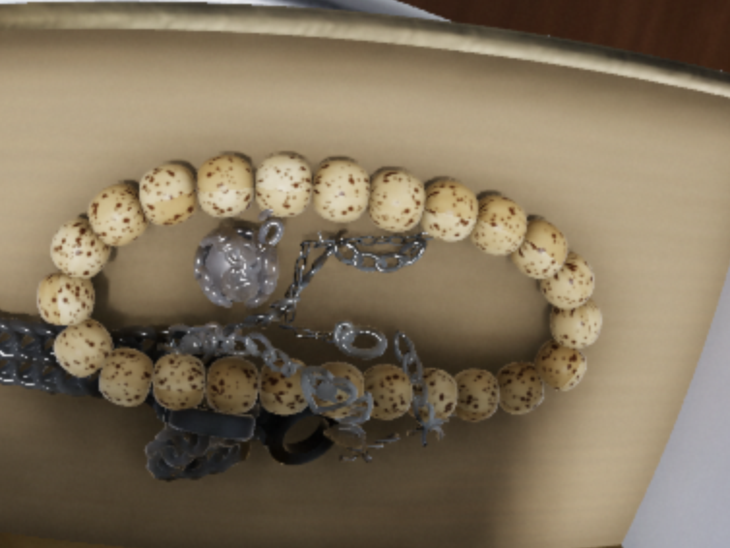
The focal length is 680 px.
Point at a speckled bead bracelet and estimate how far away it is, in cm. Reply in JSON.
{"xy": [562, 285], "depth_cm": 10.7}
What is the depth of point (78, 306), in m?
0.105
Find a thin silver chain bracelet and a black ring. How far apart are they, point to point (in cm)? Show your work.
Thin silver chain bracelet: pixel (349, 428), depth ≈ 11.5 cm
Black ring: pixel (237, 426), depth ≈ 11.0 cm
Difference across the image ≈ 1.9 cm
Depth difference = 11.5 - 11.0 = 0.5 cm
Straight-line distance = √(difference across the image² + depth difference²) = √(1.9² + 0.5²) = 2.0 cm
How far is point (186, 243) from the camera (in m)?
0.114
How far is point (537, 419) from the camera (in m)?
0.130
